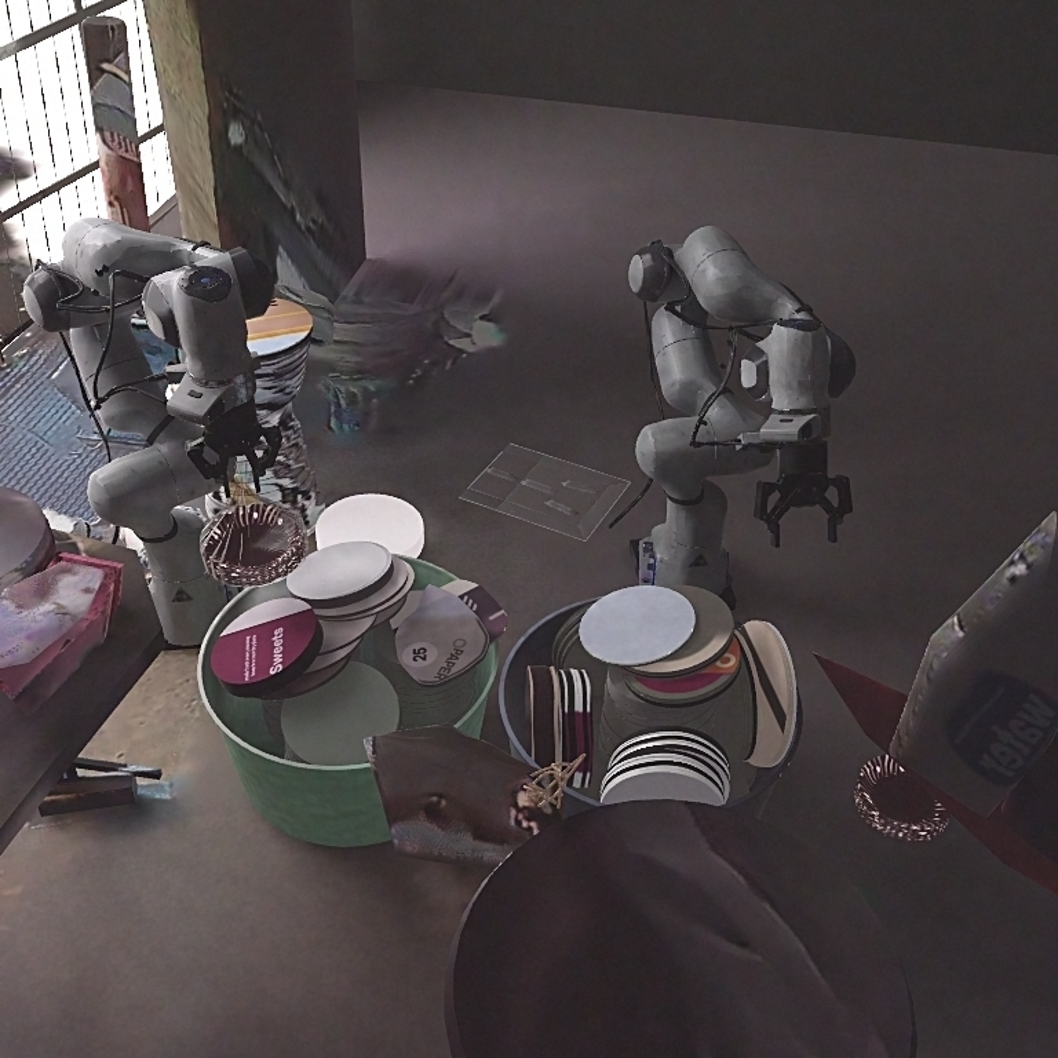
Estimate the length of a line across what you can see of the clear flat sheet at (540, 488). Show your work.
Physical span ≈ 30.2 cm
Opposite edges: (483, 470), (608, 511)
Span in pixels = √((608 - 483)² + (511 - 470)²) = 132 px
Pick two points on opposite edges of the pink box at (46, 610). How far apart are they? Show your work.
Physical span ≈ 11.8 cm
Opposite edges: (18, 582), (90, 654)
Span in pixels = √((90 - 18)² + (654 - 582)²) = 102 px
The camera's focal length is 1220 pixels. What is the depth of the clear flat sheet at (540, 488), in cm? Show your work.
Distance = focal length × physical span / span in pixels = 1220 × 30.2 / 132 = 279.1 cm
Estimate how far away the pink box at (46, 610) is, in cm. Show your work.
Distance = focal length × physical span / span in pixels = 1220 × 11.8 / 102 = 141.1 cm
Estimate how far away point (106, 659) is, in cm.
141.1
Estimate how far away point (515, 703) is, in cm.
197.1
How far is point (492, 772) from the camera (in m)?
1.610
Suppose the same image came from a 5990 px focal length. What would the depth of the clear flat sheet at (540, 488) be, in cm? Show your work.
Distance = focal length × physical span / span in pixels = 5990 × 30.2 / 132 = 1370.4 cm
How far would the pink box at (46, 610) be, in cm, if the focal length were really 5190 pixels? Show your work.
Distance = focal length × physical span / span in pixels = 5190 × 11.8 / 102 = 600.4 cm
